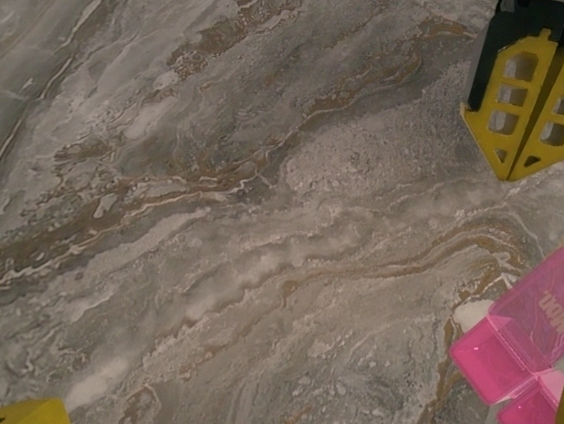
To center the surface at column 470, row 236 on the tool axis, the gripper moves 7.9 centimetres right and 4.7 centimetres down.
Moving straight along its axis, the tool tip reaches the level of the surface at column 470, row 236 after 15.7 centimetres.
